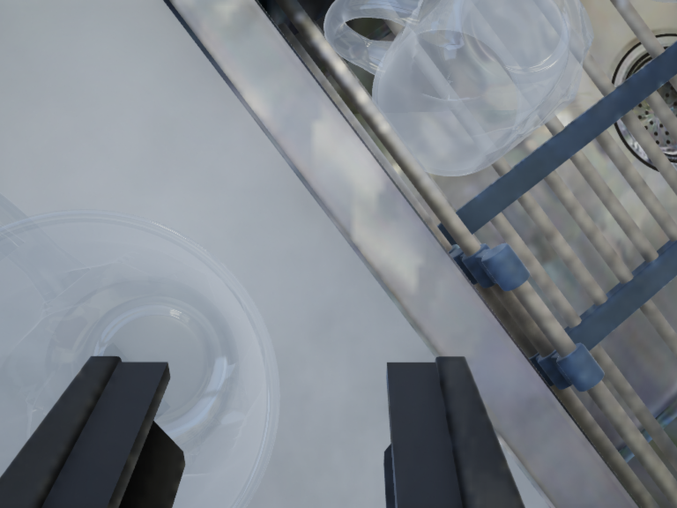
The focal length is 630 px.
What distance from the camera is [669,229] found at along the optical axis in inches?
12.51

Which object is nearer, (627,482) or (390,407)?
(390,407)

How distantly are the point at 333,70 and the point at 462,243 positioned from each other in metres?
0.086

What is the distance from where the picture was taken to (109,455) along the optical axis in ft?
0.264

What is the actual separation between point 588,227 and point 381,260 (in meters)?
0.144

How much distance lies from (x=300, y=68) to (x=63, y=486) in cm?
17.3

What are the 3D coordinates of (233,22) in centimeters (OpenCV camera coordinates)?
(-3.6, -8.0, 21.9)

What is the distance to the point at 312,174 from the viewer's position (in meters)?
0.218

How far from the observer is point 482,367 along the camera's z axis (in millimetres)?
220

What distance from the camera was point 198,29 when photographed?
21.8cm

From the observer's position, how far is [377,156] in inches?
11.17

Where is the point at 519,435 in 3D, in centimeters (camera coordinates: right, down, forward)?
(6.4, 6.3, 22.0)

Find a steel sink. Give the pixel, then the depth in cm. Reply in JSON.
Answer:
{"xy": [303, 99], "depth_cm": 22.0}

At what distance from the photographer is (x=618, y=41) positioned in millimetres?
468

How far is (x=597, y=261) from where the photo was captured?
0.447 m

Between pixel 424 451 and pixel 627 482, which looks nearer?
pixel 424 451

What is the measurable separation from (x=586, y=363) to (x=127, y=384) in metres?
0.187

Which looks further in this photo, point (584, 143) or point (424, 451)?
point (584, 143)
